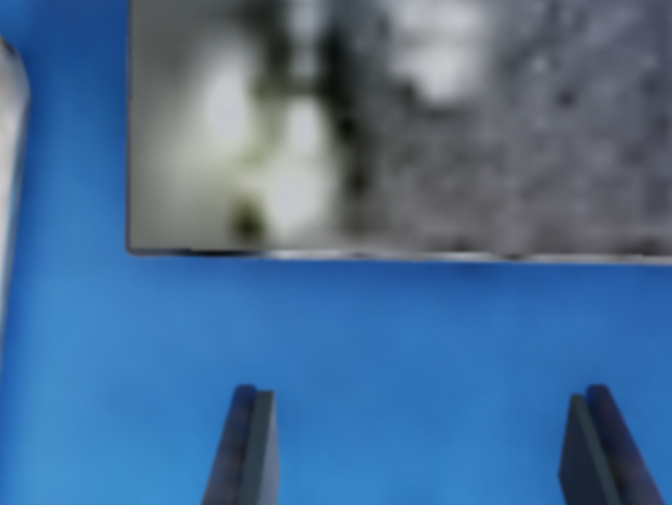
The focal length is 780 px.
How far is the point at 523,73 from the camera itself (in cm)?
11.9

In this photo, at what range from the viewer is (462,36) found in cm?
12.0

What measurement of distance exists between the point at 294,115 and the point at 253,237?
2.1 centimetres

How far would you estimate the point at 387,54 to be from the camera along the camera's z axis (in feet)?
0.40

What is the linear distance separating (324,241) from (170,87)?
3.7 centimetres

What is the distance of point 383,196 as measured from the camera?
124 millimetres

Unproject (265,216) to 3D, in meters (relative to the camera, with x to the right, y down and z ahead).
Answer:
(-0.012, -0.006, 0.128)

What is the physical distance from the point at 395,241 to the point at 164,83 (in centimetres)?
4.7

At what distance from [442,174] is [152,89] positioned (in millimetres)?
50

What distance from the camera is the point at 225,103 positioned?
12.8 cm

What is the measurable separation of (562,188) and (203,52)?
2.45 inches

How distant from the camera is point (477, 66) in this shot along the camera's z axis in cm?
12.0

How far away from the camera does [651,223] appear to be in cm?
11.7

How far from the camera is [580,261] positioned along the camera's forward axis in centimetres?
12.0

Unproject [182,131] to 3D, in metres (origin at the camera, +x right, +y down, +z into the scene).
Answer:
(-0.026, -0.020, 0.130)

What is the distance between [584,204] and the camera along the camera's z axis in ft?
0.39

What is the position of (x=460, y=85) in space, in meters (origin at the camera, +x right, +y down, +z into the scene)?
(0.020, -0.026, 0.121)
